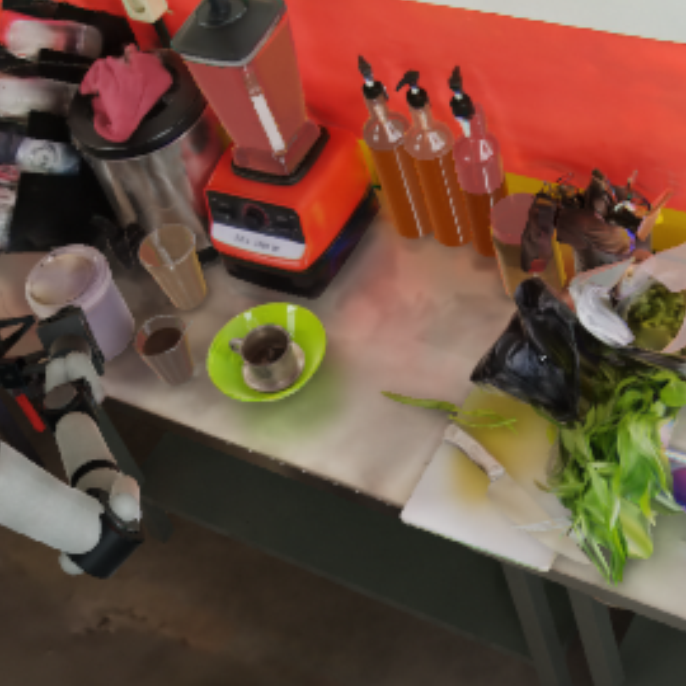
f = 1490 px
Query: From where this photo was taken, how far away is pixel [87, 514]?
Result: approximately 1.7 m
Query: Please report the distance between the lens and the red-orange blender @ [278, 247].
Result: approximately 2.2 m
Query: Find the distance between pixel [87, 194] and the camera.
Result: approximately 2.4 m
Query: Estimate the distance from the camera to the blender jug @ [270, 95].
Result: approximately 2.1 m
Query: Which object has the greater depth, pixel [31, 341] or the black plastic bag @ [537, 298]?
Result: pixel [31, 341]
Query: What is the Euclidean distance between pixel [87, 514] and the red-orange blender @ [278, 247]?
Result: approximately 0.7 m
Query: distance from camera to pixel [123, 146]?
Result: approximately 2.2 m
